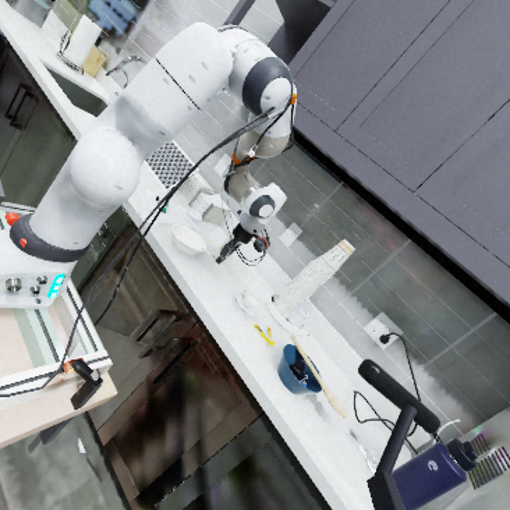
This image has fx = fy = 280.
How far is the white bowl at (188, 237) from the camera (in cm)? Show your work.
Physical size: about 13.8 cm
Edge pixels: (171, 225), (197, 252)
Size in pixels = sqrt((197 - 171)^2 + (252 - 225)^2) = 37 px
Depth = focal length * physical size / size in pixels = 280 * 13.8 / 37 = 104.4 cm
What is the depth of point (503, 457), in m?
0.788
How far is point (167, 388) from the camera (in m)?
0.960
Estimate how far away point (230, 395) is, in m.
0.852
